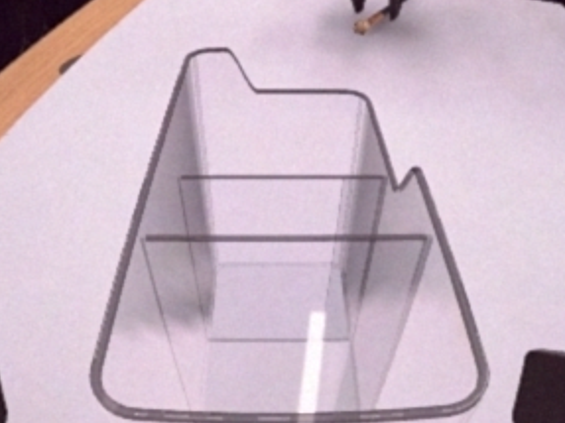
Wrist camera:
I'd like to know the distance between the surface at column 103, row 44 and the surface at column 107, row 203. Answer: approx. 22.9 cm
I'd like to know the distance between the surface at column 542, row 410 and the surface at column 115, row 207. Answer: approx. 22.5 cm
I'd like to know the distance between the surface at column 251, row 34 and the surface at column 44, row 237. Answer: approx. 27.2 cm
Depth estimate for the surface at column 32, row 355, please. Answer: approx. 18.5 cm
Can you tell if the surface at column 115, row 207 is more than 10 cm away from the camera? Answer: yes
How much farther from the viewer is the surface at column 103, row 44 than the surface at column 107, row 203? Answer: approx. 16.6 cm
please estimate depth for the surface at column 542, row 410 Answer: approx. 7.2 cm
